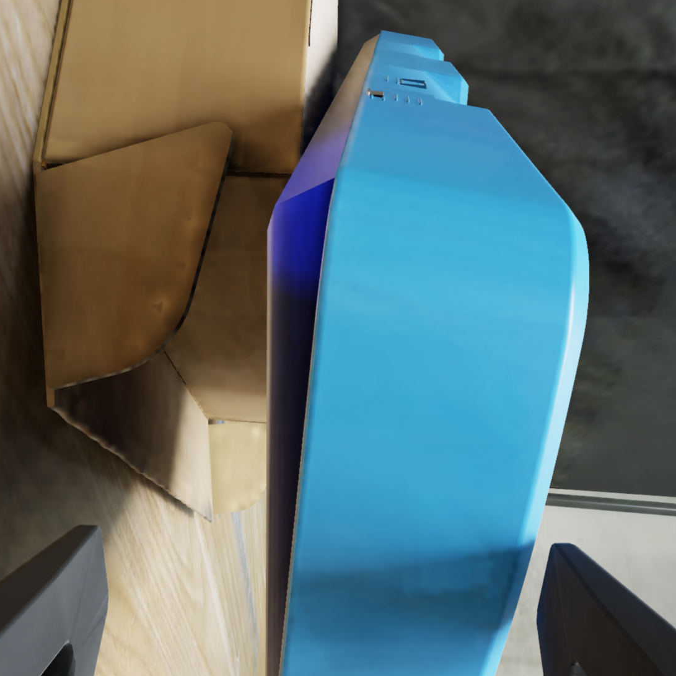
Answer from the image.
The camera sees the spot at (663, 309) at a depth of 88.2 cm.
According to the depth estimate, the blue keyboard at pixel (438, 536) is 10.7 cm from the camera.
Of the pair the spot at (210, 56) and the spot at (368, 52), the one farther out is the spot at (368, 52).
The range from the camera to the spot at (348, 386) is 10.0 cm.
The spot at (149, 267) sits 17.6 cm from the camera.
